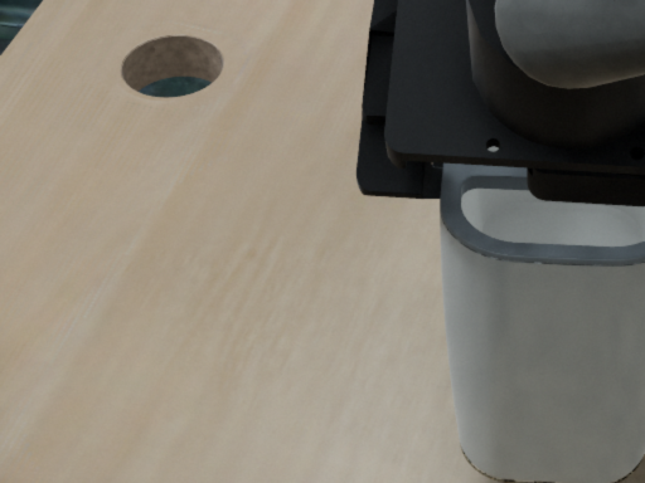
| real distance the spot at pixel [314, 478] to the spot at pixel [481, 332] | 12.6 cm |
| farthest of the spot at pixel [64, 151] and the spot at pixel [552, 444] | the spot at pixel [64, 151] |
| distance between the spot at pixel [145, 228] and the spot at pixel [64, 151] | 6.8 cm |
